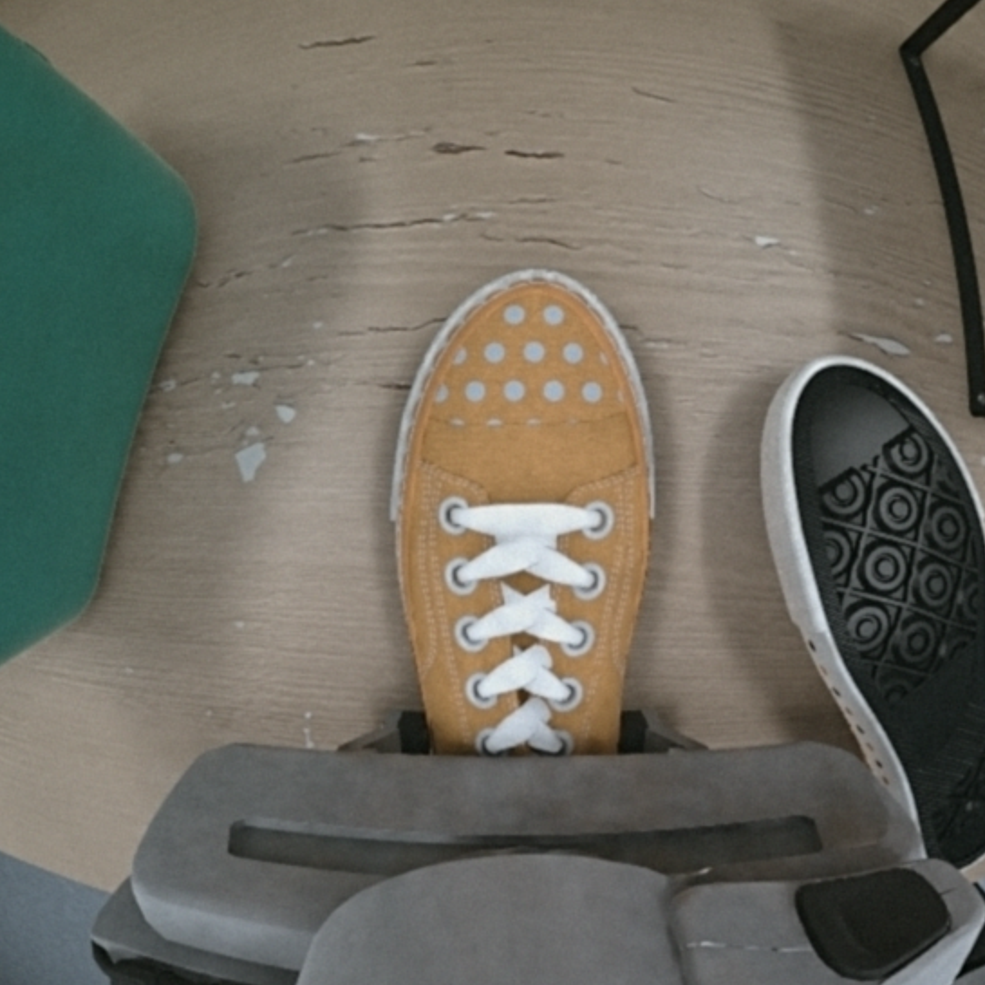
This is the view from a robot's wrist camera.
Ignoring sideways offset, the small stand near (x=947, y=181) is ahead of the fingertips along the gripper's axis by 0.6 in.
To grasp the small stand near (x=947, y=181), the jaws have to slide right.
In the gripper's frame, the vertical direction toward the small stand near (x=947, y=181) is up.
